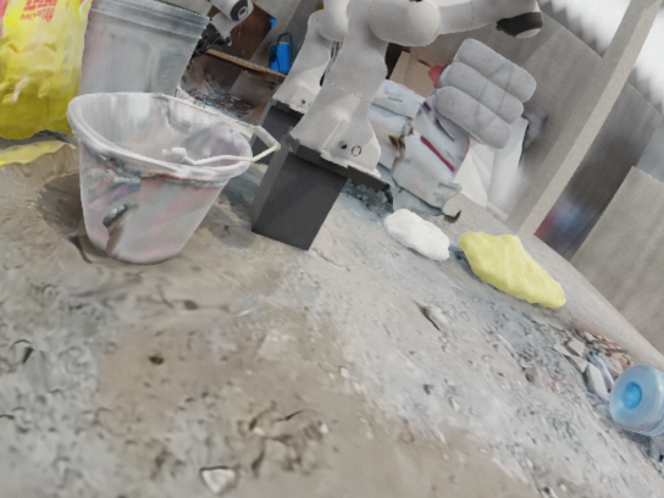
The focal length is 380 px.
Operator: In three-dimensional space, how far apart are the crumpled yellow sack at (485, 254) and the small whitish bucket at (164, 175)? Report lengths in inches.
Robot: 58.6
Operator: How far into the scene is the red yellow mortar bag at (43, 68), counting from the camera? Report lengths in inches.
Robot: 18.6
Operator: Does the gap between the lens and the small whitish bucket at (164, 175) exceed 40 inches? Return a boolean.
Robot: False
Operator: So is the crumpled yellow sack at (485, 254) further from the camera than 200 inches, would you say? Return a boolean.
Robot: False
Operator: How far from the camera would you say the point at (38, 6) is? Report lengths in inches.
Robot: 16.2
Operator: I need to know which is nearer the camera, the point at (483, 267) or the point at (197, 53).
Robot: point at (197, 53)
